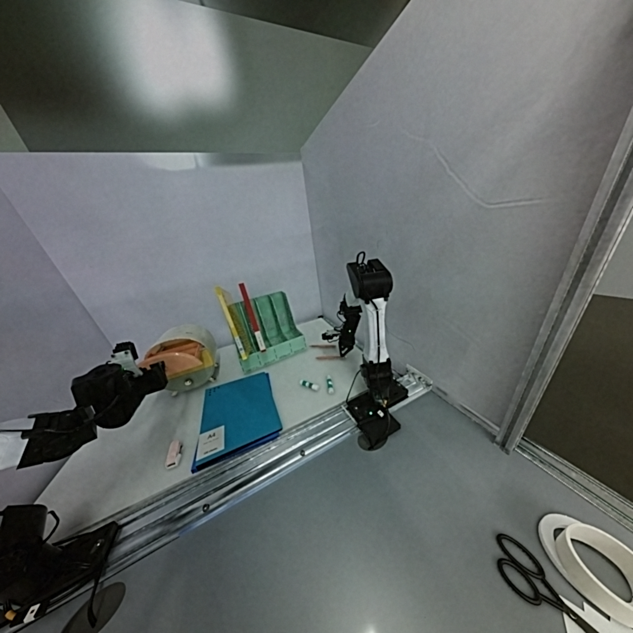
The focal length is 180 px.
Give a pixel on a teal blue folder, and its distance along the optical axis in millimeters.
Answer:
(247, 407), 650 millimeters

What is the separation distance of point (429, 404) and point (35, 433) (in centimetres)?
86.7

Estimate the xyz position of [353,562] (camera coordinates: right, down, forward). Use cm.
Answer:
(6.6, 44.0, 32.7)

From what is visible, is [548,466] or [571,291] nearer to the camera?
[571,291]

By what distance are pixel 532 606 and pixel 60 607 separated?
0.797 meters

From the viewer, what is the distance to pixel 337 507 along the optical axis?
1.295 feet

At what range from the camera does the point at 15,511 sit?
0.322 meters

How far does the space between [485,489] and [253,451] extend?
1.869 ft

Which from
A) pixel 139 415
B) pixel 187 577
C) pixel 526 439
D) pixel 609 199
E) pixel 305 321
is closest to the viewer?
pixel 609 199

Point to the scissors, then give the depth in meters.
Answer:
[542,576], 0.286 meters

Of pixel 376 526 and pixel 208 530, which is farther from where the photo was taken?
pixel 208 530

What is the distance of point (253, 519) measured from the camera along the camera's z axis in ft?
1.296

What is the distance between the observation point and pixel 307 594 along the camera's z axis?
30.4 centimetres

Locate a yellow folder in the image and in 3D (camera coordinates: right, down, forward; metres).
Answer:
[238, 336], at (-0.324, 0.081, 0.760)

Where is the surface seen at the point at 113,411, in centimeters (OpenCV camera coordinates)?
(-40.7, 19.0, 36.7)

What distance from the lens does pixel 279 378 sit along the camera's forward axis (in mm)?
797

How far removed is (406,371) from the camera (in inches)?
28.18

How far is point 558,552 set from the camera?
0.296 metres

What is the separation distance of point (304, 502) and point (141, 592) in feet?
1.013

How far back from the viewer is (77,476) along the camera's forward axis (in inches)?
21.05
